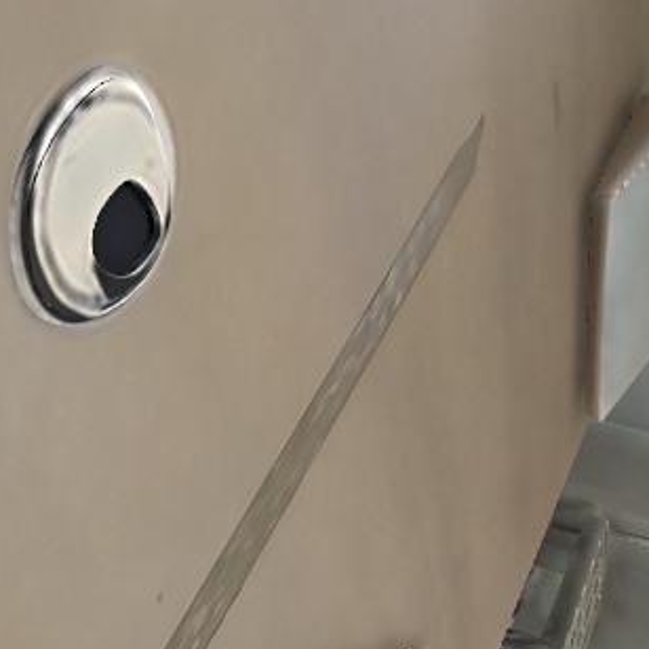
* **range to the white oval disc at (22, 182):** 24.7 cm
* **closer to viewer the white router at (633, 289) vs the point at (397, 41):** the point at (397, 41)
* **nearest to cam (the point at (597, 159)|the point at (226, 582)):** the point at (226, 582)
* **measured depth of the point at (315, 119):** 36.3 cm
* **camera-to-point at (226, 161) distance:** 32.1 cm
